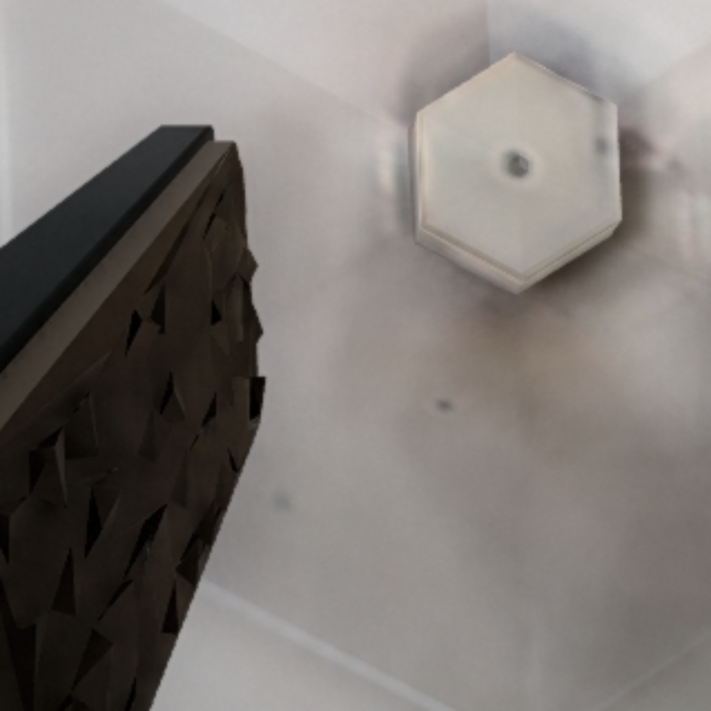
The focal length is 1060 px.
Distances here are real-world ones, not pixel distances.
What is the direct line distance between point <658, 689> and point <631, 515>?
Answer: About 17 mm.
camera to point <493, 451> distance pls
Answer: About 116 mm.
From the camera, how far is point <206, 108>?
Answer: About 117 mm.
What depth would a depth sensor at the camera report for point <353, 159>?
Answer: About 119 mm.
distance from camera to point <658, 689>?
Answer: About 109 mm.
